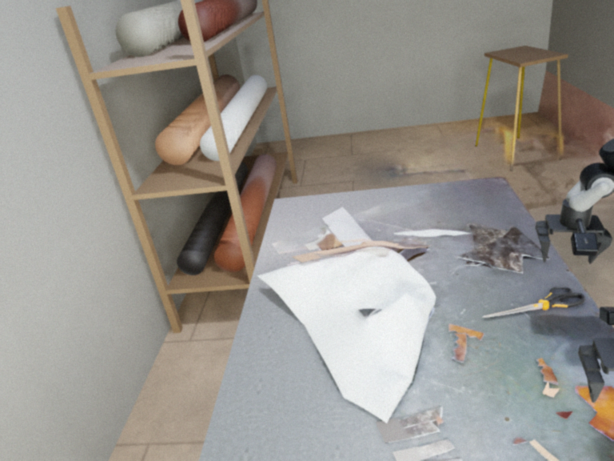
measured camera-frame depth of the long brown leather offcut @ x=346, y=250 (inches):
52.8
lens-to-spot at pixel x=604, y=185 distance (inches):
36.1
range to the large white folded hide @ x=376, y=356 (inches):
40.8
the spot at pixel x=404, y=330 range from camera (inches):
42.3
